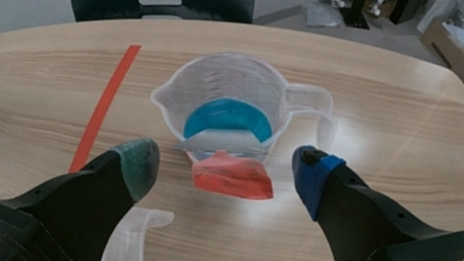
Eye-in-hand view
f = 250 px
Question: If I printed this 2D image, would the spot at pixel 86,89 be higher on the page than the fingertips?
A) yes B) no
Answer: A)

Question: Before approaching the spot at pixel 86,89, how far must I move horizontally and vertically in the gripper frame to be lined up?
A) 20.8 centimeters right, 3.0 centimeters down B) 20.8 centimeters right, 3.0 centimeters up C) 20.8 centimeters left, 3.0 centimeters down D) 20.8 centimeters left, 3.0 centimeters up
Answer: C)

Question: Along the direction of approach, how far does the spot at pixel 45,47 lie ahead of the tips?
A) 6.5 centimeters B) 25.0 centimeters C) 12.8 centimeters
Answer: B)

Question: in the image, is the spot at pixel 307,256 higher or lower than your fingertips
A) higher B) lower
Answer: B)

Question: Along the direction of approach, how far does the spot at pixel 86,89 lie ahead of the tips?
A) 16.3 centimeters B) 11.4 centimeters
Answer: A)

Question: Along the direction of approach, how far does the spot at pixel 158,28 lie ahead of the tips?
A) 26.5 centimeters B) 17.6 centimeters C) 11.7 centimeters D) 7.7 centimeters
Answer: A)

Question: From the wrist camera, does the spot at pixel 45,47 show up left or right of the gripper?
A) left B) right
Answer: A)

